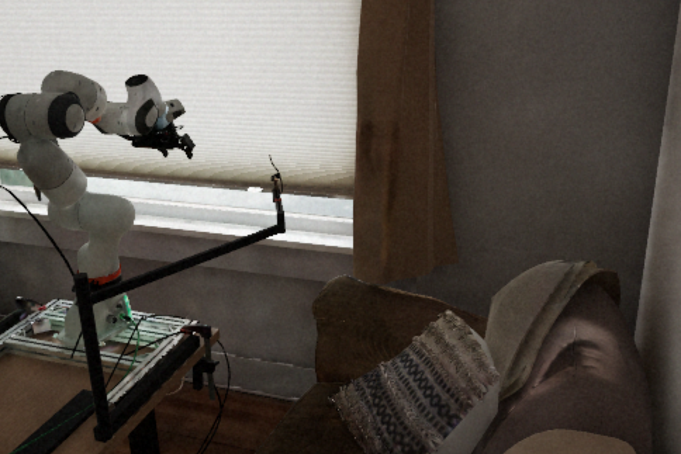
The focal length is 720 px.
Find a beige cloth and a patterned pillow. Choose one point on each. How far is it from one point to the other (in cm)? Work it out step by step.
Beige cloth: at (505, 336), depth ≈ 186.5 cm
Patterned pillow: at (379, 408), depth ≈ 197.4 cm
Gap in the image plane ≈ 39.0 cm
Depth gap = 197.4 − 186.5 = 10.9 cm
Distance = √(gap in the image plane² + depth gap²) = √(39.0² + 10.9²) = 40.5 cm
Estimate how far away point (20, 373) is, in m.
1.921
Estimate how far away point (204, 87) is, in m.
2.487
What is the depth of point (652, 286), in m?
2.123
